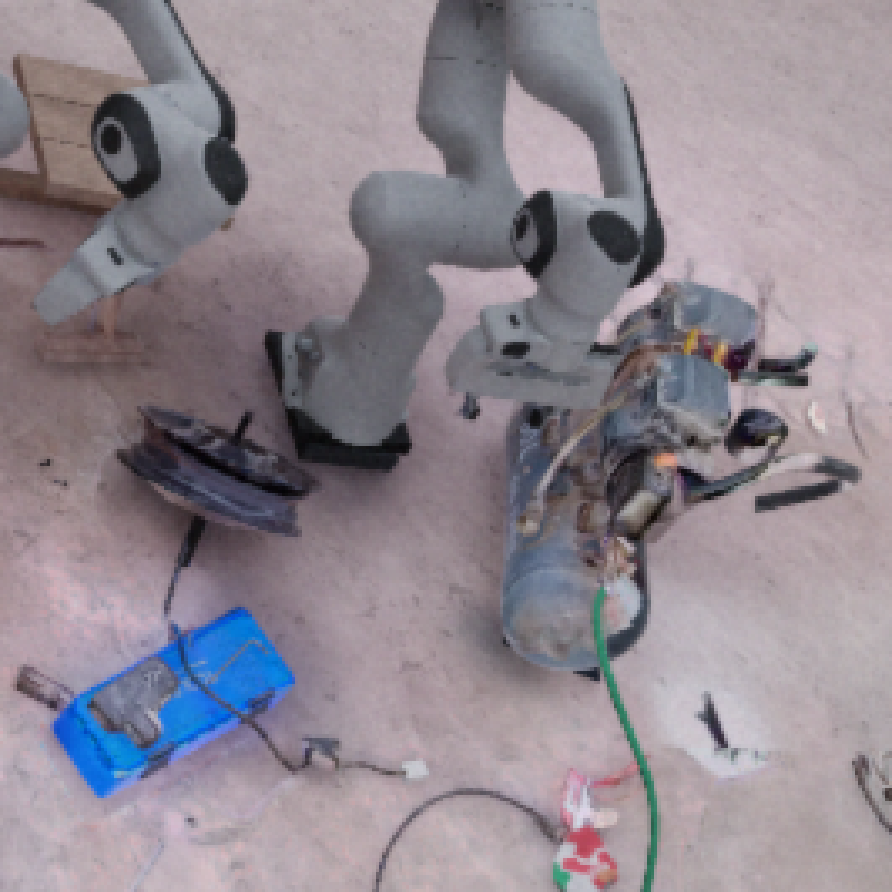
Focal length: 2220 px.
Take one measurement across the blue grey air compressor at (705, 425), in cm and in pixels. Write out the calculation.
True size ≈ 53.4 cm
Edge pixels: (503, 581), (814, 342)
Size in pixels = sqrt((814 - 503)^2 + (581 - 342)^2) = 392 px
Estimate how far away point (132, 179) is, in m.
2.332
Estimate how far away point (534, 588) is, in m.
2.799
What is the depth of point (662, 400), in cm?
272.3
